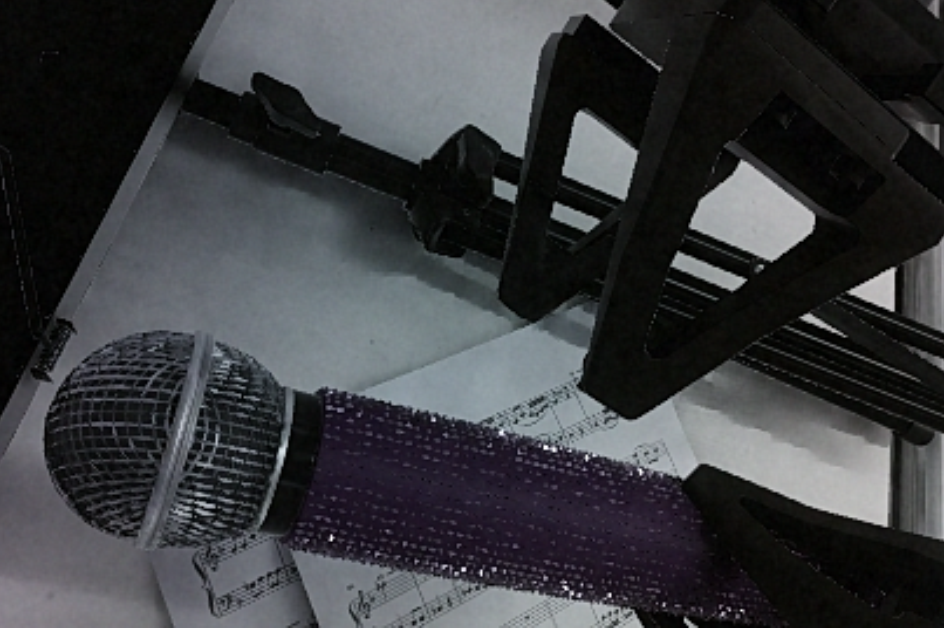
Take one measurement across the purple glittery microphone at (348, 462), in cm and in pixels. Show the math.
True size ~ 16.0 cm
Opposite edges: (44, 424), (695, 507)
Size in the image = sqrt((695 - 44)**2 + (507 - 424)**2) = 656 px
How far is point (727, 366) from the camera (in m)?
0.506
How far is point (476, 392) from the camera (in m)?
0.434
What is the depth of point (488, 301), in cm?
45.5
